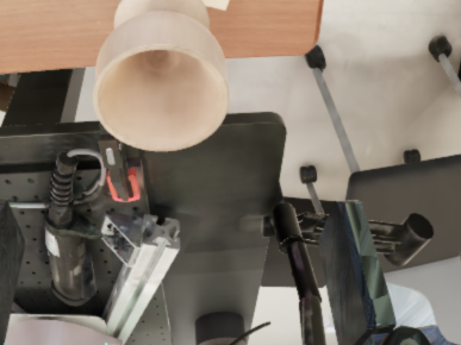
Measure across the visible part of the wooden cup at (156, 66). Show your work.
True span ≈ 4.4 cm
Edge pixels: (95, 66), (226, 66)
Span in pixels = 226 − 95 = 131 px
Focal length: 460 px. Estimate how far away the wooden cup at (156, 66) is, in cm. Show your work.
Distance from the camera = focal length × true span ÷ span in pixels = 460 × 4.4 ÷ 131 = 15.5 cm
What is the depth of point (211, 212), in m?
0.507
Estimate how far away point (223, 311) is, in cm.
67.3
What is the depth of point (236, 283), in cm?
61.7
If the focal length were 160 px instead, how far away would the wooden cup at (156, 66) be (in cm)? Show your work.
Distance from the camera = focal length × true span ÷ span in pixels = 160 × 4.4 ÷ 131 = 5.4 cm
